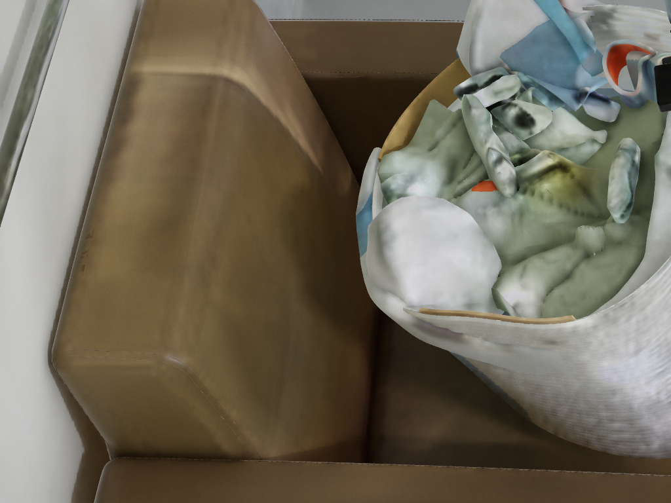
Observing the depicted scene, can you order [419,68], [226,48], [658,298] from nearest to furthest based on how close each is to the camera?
[658,298] → [226,48] → [419,68]

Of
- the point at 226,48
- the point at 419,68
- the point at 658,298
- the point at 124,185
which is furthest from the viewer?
the point at 419,68

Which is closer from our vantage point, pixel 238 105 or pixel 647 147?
pixel 647 147

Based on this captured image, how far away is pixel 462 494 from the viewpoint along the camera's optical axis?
155.2cm

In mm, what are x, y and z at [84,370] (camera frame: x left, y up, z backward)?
(232, -110, -1522)

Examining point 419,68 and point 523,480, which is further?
point 419,68

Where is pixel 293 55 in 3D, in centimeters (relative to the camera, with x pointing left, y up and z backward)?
(5.0, 23.6, -199.4)

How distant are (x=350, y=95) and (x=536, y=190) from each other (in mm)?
408

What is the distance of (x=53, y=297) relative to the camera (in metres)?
1.555

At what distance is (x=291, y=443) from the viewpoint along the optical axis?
1675 mm

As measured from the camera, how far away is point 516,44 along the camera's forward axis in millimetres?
1715

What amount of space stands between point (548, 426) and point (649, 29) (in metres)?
0.440

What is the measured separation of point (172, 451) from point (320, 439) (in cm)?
20.1

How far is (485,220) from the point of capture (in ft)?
5.478

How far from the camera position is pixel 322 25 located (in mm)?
2030

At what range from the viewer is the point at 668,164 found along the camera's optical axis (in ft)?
5.084

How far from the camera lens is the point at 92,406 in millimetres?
1561

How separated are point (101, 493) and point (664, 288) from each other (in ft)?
1.863

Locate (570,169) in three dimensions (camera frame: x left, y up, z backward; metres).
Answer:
(-0.233, 0.082, -1.637)

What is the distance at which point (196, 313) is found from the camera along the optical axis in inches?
61.27

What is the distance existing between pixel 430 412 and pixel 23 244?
63.5 cm

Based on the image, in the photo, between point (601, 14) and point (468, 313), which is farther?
point (601, 14)

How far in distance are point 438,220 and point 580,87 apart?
0.779 ft
